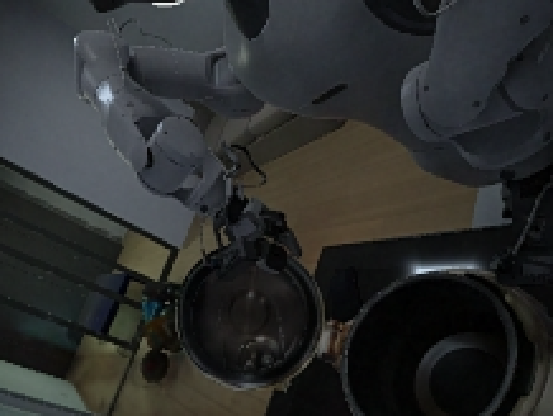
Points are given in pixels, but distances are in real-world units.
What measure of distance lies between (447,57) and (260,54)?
0.352 meters

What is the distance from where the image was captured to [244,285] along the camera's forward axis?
2.444ft

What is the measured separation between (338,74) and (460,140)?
0.767 ft

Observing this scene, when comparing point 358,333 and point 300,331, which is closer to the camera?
point 358,333

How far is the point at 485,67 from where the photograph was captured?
0.358 m

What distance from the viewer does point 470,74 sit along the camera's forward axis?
0.366m

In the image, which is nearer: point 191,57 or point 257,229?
point 257,229

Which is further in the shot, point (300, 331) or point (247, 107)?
point (247, 107)

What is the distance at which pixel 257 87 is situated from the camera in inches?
28.32

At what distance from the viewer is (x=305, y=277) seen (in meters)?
0.733

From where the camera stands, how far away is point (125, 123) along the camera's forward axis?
562 millimetres

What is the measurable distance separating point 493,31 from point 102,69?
22.19 inches

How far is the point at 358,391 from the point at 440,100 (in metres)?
0.423

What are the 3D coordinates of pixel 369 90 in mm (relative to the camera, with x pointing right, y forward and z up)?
(123, 693, 172)

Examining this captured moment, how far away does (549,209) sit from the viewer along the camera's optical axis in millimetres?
417

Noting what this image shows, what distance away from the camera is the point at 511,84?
0.370 metres

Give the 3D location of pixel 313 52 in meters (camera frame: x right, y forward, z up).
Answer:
(0.033, 0.613, 0.208)
